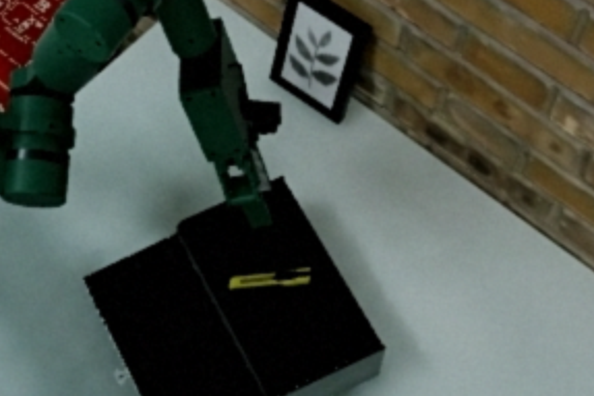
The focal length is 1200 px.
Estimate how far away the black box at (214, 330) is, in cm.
136.7
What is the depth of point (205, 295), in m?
1.43
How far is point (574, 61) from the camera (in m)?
1.20
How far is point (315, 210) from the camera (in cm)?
147.8
